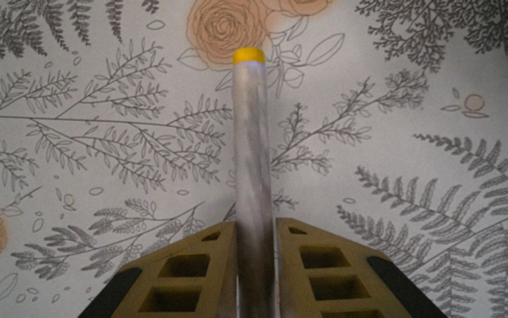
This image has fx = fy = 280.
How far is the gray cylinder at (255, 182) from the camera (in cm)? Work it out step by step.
Actual span: about 1.2 cm
Endpoints: (234, 183), (271, 182)
Span in pixels = sqrt((271 - 234)^2 + (183 - 182)^2) = 37 px
Depth = focal length * actual span / span in pixels = 280 * 1.2 / 37 = 9.1 cm
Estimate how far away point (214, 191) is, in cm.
14.0
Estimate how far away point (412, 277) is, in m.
0.128
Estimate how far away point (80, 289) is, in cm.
15.1
